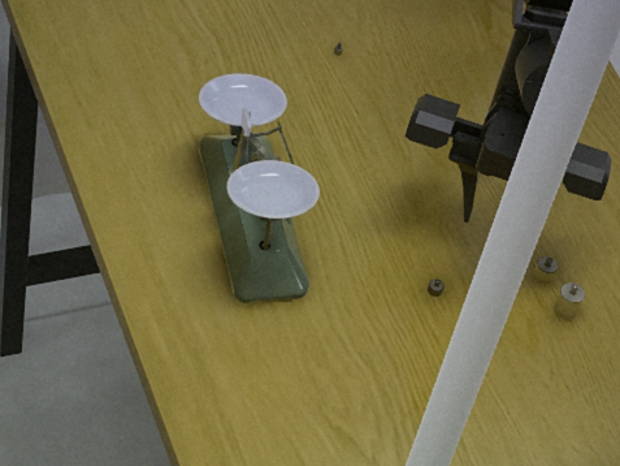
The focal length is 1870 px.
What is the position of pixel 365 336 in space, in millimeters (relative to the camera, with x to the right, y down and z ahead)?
(51, 94, 1698)

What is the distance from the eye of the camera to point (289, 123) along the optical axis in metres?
1.85

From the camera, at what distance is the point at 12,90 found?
2.13 meters

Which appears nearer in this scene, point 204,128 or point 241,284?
point 241,284

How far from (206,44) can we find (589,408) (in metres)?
0.54

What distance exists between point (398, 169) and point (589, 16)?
1095mm

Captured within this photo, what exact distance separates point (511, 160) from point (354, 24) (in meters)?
0.38

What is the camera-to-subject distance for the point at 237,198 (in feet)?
5.39

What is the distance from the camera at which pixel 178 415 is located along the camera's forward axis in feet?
5.29

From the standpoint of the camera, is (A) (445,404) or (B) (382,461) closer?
(A) (445,404)

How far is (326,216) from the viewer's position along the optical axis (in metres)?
1.78

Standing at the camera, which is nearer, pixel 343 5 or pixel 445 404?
pixel 445 404

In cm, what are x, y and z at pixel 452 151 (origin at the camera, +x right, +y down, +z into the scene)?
(13.0, -7.4, 170.7)

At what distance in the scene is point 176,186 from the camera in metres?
1.78

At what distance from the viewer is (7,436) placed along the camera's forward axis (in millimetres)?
2439

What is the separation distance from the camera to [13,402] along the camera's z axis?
8.116ft

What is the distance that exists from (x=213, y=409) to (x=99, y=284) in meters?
1.02
